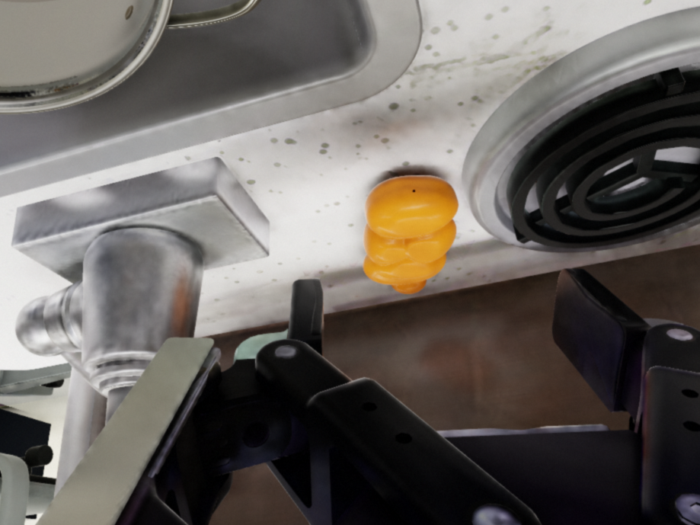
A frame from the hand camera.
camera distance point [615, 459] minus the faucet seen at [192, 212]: -13.2 cm
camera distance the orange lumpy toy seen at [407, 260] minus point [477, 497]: 18.4 cm
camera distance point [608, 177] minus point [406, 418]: 15.1 cm
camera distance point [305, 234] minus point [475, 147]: 5.2 cm
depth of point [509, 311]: 33.1 cm
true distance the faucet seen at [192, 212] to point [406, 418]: 15.5 cm
